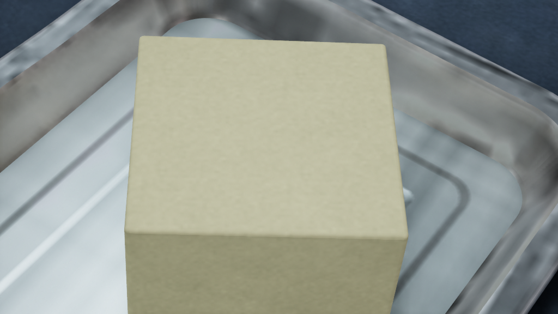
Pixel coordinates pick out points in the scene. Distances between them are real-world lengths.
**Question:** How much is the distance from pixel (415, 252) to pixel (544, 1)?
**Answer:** Approx. 14.1 centimeters

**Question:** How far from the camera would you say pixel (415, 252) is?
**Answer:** Approx. 37.9 centimeters

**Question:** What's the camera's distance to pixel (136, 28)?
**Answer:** Approx. 42.9 centimeters

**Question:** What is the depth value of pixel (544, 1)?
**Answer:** Approx. 46.9 centimeters

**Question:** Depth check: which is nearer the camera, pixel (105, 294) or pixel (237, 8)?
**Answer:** Pixel (105, 294)

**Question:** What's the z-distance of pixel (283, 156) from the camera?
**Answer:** Approx. 31.1 centimeters

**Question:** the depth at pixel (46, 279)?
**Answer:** Approx. 36.3 centimeters

